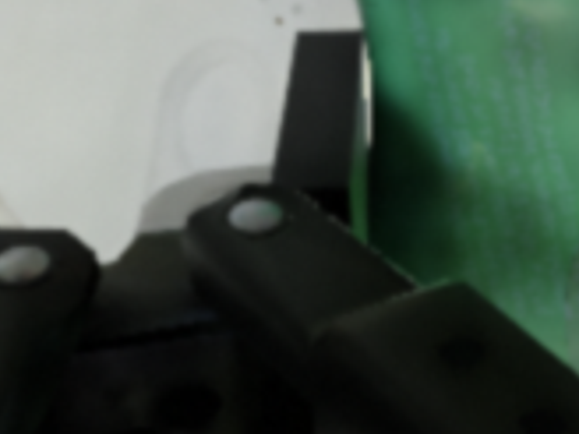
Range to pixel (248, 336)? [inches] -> 5 inches
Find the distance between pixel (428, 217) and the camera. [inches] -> 6 inches
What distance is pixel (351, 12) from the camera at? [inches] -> 12 inches
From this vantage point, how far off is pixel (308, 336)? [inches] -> 4 inches
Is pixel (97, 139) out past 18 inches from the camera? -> no
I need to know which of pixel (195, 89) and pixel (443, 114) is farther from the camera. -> pixel (195, 89)
